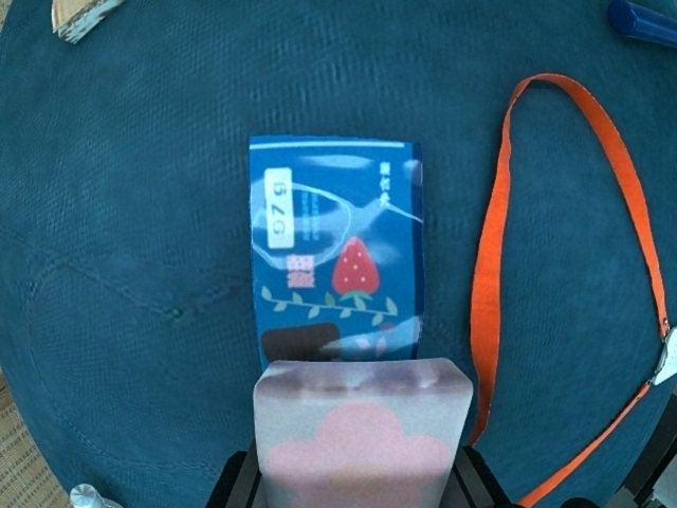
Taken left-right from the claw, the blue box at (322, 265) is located 1.1 cm to the left.
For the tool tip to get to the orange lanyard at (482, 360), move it 6.3 cm to the right, 1.8 cm up and 4.4 cm forward.
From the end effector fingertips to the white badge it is 29.8 cm.
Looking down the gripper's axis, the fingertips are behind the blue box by 1.2 cm.
